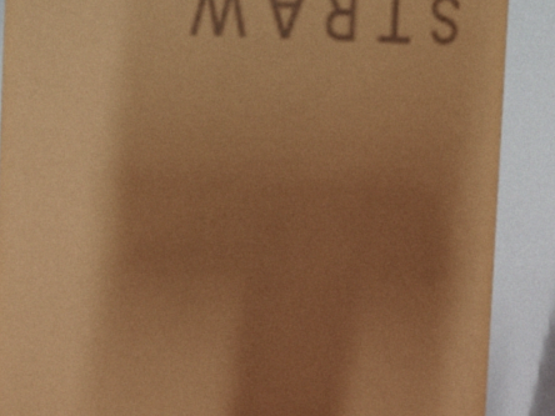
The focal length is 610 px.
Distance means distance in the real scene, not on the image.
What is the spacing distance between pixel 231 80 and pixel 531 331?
116 millimetres

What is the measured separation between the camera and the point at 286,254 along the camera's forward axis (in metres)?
0.077

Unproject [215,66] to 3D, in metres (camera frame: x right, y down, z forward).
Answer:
(-0.008, -0.018, 0.076)

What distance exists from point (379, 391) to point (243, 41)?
1.83 inches

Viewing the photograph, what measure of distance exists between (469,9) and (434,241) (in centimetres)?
2.9

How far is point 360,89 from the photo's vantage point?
76 mm

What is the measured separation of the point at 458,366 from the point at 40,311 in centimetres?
5.3

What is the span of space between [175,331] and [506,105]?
0.114 meters

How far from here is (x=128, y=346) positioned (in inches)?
3.00

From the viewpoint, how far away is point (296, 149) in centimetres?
7.6

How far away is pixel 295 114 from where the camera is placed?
3.00 inches

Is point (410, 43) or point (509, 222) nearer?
point (410, 43)

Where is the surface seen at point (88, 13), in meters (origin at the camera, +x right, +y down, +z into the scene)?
(-0.024, -0.024, 0.075)

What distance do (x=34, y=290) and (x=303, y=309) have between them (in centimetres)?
3.4

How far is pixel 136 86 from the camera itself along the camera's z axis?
0.075 metres

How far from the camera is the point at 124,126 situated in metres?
0.075

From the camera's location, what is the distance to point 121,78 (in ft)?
0.246

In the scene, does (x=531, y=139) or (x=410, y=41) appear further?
(x=531, y=139)

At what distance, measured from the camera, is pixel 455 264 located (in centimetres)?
7.7

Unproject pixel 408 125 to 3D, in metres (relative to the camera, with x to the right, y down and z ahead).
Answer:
(0.016, -0.010, 0.077)

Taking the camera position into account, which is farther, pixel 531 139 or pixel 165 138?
pixel 531 139
